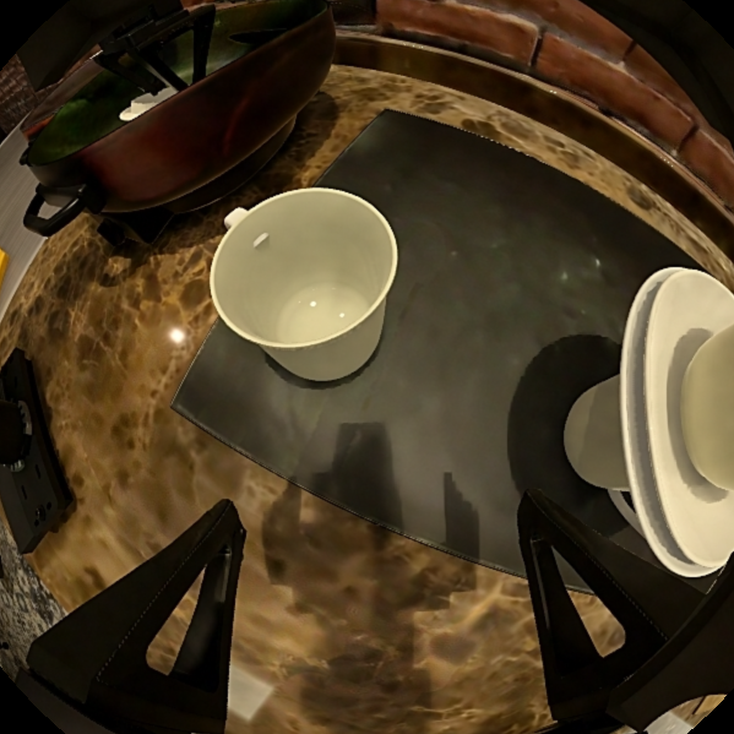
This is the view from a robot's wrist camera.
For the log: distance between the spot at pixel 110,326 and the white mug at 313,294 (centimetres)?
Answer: 20.8
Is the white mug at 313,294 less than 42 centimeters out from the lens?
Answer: yep
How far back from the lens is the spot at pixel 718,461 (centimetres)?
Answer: 7.3
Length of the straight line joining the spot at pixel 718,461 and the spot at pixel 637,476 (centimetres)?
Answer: 3.9
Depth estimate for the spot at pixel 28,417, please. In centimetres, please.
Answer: 19.6
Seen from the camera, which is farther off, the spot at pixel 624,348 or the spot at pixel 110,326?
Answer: spot at pixel 110,326
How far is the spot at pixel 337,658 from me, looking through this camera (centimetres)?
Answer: 17.6
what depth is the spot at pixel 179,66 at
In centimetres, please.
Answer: 27.4
